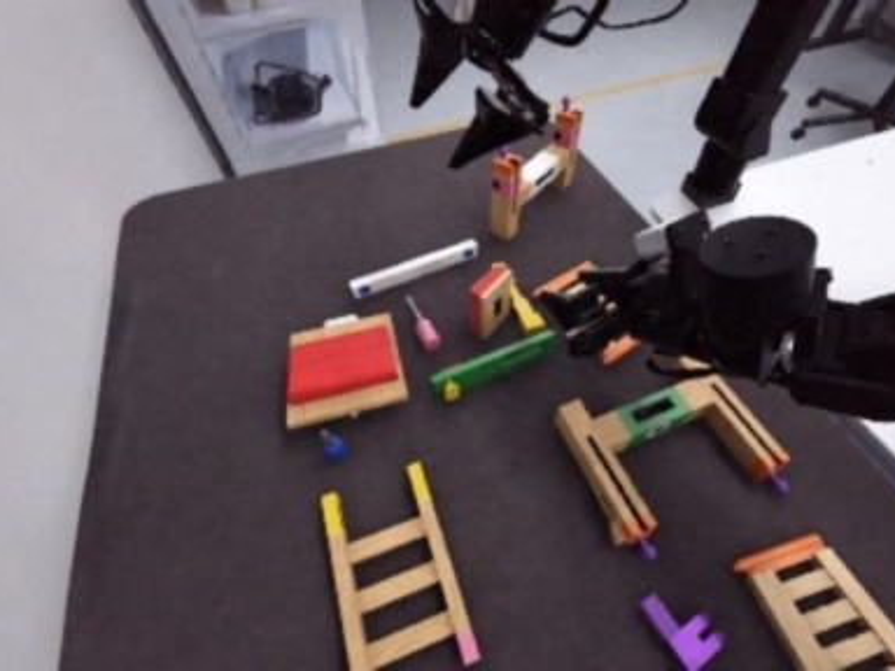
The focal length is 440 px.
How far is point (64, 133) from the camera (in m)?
0.59
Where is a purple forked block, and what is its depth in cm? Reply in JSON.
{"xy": [681, 651], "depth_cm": 32.9}
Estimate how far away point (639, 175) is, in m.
1.95
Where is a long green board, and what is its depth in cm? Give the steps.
Pixel: (490, 366)
Edges: (433, 391), (556, 334)
Apparent size = √((556 − 433)² + (391 − 334)²) = 136 px
Real size ≈ 14.5 cm
Depth = focal length × real size / apparent size = 440 × 14.5 / 136 = 46.9 cm
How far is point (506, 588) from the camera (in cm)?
36.7
